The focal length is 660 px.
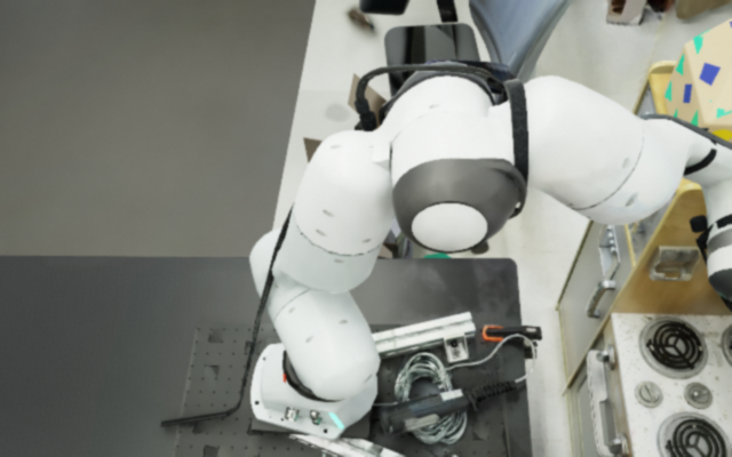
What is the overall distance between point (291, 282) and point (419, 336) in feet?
1.500

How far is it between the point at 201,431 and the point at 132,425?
13.8 centimetres

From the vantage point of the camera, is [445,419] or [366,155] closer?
[366,155]

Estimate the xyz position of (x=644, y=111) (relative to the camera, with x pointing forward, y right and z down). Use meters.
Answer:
(1.231, 0.520, -0.219)

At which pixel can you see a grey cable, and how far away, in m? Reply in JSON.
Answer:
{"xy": [404, 383], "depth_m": 1.189}

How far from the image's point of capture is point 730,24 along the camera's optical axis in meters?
1.018

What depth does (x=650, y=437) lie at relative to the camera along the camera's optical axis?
128.1cm

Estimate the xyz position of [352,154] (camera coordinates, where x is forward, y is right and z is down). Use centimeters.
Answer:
(65.2, -1.3, -7.3)

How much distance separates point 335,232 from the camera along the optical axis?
0.682 m

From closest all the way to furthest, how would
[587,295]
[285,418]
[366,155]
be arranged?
[366,155], [285,418], [587,295]

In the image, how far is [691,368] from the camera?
4.380ft

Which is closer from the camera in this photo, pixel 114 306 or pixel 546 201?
pixel 114 306

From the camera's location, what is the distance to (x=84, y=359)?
1302 millimetres

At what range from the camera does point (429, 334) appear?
4.013 ft

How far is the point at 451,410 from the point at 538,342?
92.8cm

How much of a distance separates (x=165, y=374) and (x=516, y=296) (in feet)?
2.304

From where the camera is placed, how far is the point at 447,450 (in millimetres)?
1148

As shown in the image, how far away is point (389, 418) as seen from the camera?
1125 millimetres
